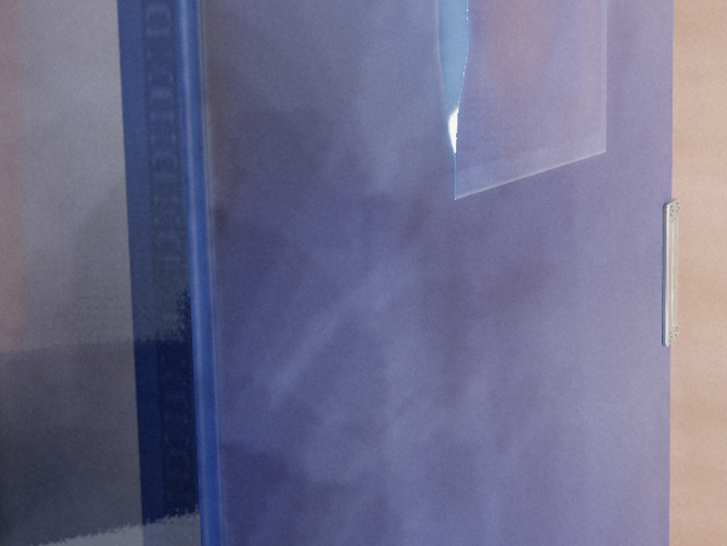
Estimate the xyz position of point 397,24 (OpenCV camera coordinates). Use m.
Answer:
(0.005, -0.033, 0.186)

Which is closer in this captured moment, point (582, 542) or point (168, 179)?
point (168, 179)

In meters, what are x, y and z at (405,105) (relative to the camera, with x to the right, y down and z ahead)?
(0.006, -0.023, 0.190)

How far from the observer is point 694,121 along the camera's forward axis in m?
0.479

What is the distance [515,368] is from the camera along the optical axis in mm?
239

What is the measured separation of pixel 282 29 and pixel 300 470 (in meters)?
0.051

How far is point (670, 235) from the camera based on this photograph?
0.342 meters

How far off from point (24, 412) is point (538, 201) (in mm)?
117

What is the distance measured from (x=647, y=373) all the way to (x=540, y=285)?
0.302 feet

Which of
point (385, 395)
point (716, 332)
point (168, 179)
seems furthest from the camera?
point (716, 332)

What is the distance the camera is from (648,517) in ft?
1.114

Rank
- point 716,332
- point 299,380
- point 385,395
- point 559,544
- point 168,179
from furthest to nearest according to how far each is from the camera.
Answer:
1. point 716,332
2. point 559,544
3. point 385,395
4. point 299,380
5. point 168,179

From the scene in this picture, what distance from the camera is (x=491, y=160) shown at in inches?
8.75

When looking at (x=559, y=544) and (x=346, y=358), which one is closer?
(x=346, y=358)

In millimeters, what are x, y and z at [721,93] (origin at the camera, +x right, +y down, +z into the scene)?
(122, -61, 472)

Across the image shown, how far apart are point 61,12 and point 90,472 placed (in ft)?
0.161

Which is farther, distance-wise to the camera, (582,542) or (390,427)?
(582,542)

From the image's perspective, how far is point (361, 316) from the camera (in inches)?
7.08

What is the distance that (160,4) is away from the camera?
140 mm

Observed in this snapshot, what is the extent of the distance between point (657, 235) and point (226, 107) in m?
0.207

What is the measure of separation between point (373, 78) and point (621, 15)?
0.130 meters

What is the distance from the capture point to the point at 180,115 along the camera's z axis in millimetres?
141

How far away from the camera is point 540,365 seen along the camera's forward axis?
252mm
